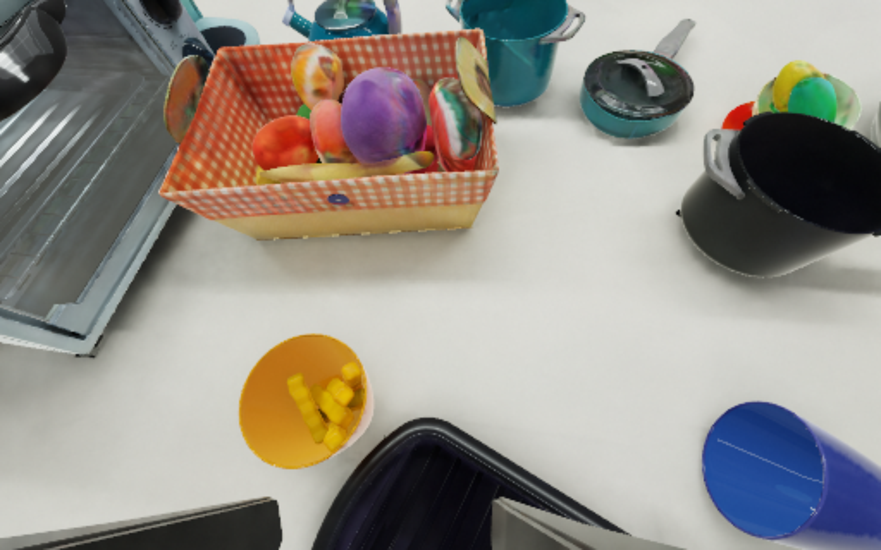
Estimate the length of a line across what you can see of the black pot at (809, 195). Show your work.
Physical span ≈ 12.9 cm
Opposite edges: (780, 112), (780, 274)
Apparent span = 274 − 112 = 162 px
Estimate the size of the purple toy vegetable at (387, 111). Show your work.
Physical span ≈ 7.1 cm
Opposite edges: (341, 124), (423, 103)
Apparent span = √((423 − 341)² + (124 − 103)²) = 85 px
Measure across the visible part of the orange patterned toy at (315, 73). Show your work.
Physical span ≈ 4.8 cm
Opposite edges: (293, 82), (342, 64)
Apparent span = √((342 − 293)² + (82 − 64)²) = 52 px
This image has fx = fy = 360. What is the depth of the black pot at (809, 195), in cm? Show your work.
Depth = focal length × physical span ÷ apparent span = 360 × 12.9 ÷ 162 = 28.7 cm
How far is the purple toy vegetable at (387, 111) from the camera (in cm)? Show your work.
Depth = focal length × physical span ÷ apparent span = 360 × 7.1 ÷ 85 = 30.1 cm
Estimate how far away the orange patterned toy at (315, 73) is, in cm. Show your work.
Depth = focal length × physical span ÷ apparent span = 360 × 4.8 ÷ 52 = 33.2 cm
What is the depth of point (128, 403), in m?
0.302
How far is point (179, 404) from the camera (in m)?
0.298
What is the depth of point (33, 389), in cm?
31.3
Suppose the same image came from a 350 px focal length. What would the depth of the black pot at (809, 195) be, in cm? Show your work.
Depth = focal length × physical span ÷ apparent span = 350 × 12.9 ÷ 162 = 27.9 cm
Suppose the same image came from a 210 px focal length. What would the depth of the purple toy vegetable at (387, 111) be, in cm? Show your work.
Depth = focal length × physical span ÷ apparent span = 210 × 7.1 ÷ 85 = 17.5 cm
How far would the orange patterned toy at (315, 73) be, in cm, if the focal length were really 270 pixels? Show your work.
Depth = focal length × physical span ÷ apparent span = 270 × 4.8 ÷ 52 = 24.9 cm
